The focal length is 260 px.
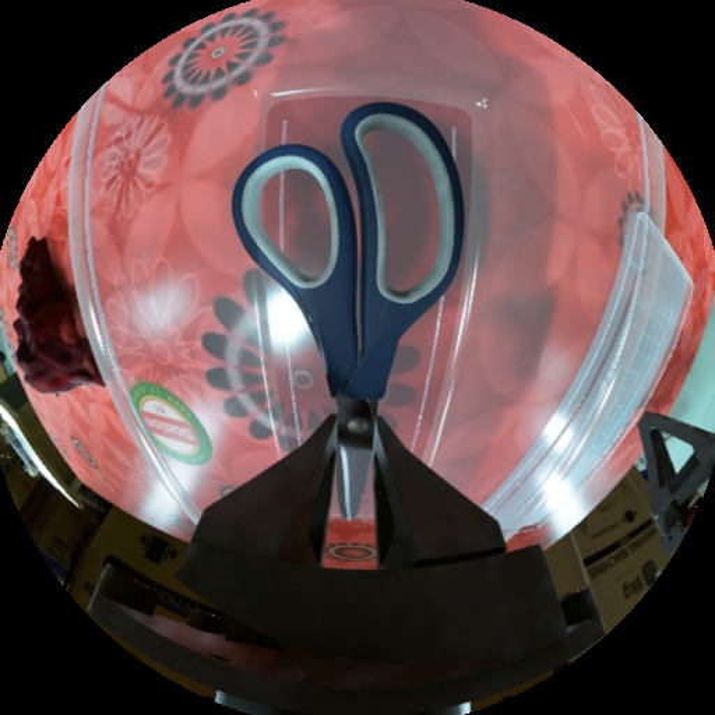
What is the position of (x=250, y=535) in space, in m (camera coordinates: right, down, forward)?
(-0.019, 0.032, 0.036)

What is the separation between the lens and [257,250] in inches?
2.82

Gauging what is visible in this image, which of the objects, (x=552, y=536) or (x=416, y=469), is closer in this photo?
(x=416, y=469)

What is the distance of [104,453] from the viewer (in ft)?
0.584

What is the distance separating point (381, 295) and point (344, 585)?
75 millimetres

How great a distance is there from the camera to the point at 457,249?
0.070 metres

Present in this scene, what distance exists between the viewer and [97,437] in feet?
0.542

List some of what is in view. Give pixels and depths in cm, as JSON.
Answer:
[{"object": "blue handled scissors", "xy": [391, 309], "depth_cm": 8.0}, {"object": "dark red cloth", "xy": [76, 355], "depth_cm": 9.6}]

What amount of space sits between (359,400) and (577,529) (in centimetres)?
101.1

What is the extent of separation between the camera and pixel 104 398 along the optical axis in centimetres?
13.4

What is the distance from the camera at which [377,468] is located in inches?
3.81

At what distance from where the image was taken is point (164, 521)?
0.805 feet

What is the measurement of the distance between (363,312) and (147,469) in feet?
0.846

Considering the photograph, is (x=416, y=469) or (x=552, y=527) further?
(x=552, y=527)

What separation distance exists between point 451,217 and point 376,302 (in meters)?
0.036

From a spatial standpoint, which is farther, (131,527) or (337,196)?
(131,527)

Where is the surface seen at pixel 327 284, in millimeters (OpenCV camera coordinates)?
(-9, -23, 77)

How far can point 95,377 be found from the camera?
104 mm
